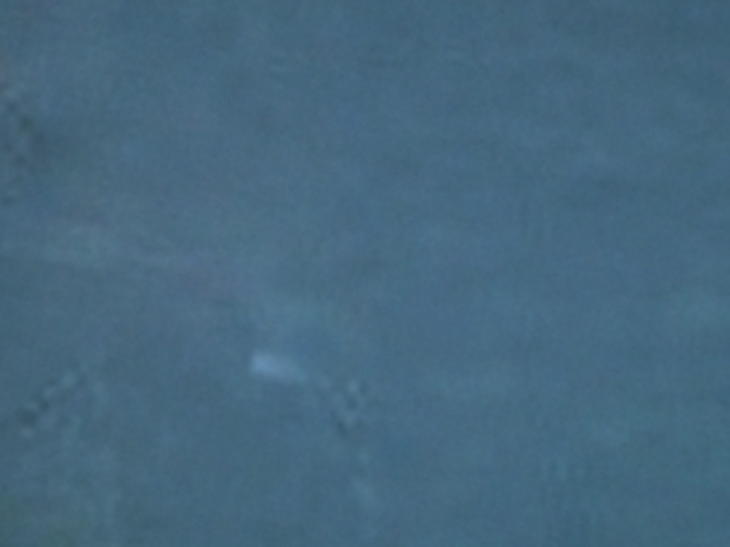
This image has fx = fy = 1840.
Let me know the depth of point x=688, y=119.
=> 492mm.
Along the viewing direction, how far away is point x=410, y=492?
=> 462mm.
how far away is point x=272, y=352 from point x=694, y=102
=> 132mm.
